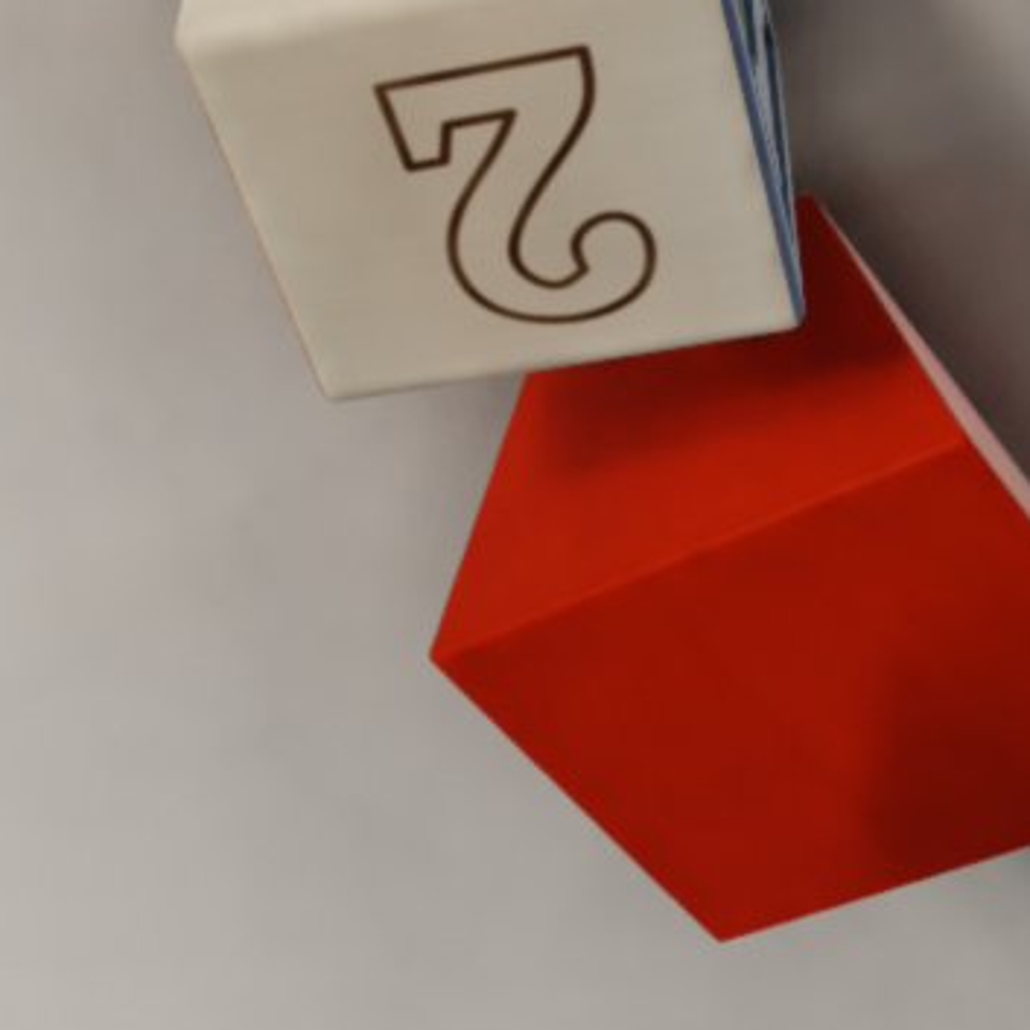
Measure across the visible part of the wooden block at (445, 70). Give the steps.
Real size ~ 3.6 cm
Opposite edges: (201, 110), (770, 18)
Size in pixels = sqrt((770 - 201)**2 + (110 - 18)**2) = 576 px
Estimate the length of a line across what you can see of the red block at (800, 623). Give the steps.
Real size ~ 4.1 cm
Opposite edges: (557, 786), (1023, 475)
Size in pixels = sqrt((1023 - 557)**2 + (786 - 475)**2) = 560 px
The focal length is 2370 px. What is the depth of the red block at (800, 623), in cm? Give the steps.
Distance = focal length * real size / size in pixels = 2370 * 4.1 / 560 = 17.4 cm
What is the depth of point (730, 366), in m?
0.165
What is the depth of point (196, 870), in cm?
24.2
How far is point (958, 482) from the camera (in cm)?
14.9
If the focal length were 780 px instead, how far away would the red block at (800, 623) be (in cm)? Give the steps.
Distance = focal length * real size / size in pixels = 780 * 4.1 / 560 = 5.7 cm
